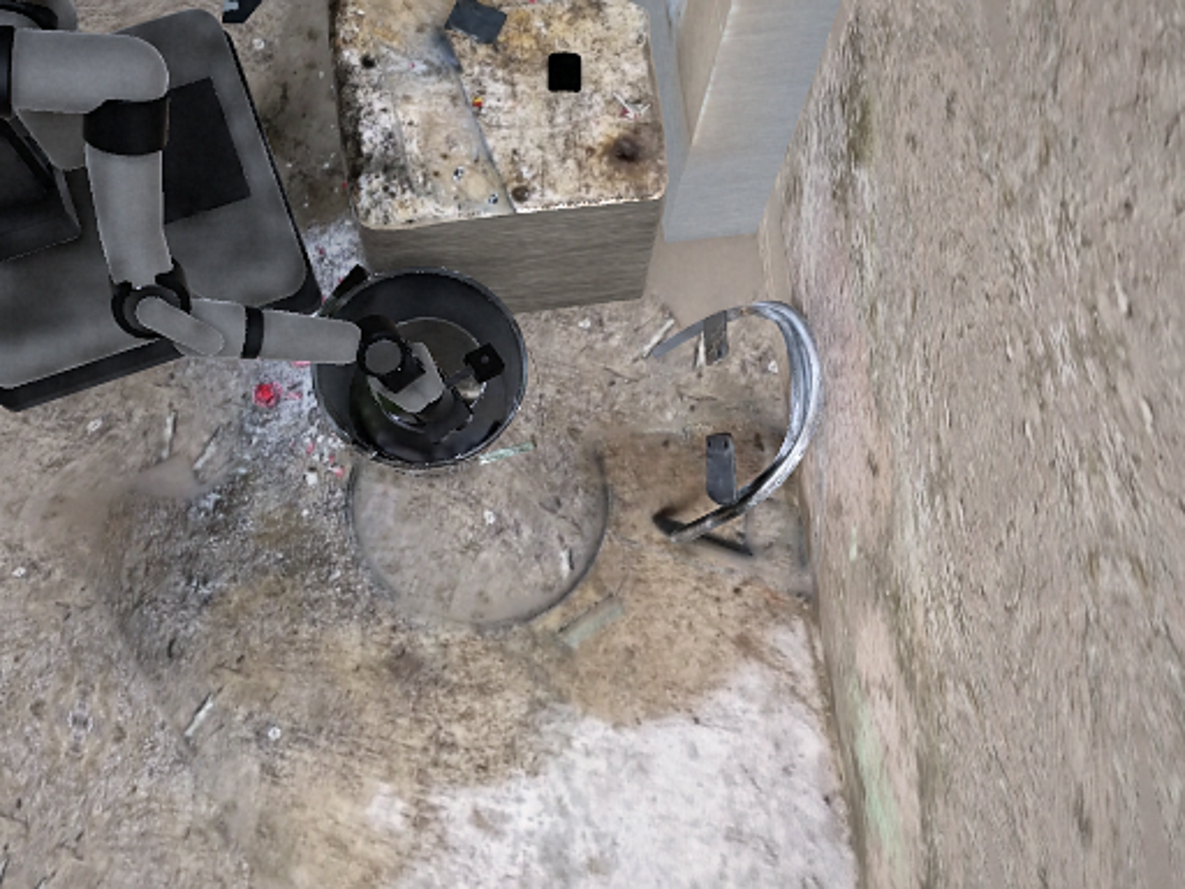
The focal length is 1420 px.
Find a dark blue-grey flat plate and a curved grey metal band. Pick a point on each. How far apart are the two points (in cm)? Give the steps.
Dark blue-grey flat plate: at (489, 19), depth: about 189.9 cm
Curved grey metal band: at (718, 482), depth: about 201.4 cm
Gap across the image: about 69.8 cm
Depth gap = 201.4 - 189.9 = 11.5 cm
Straight-line distance = sqrt(gap across the image^2 + depth gap^2) = sqrt(69.8^2 + 11.5^2) = 70.7 cm
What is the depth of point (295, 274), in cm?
201.9
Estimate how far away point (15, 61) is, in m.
1.44
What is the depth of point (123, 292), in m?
1.61
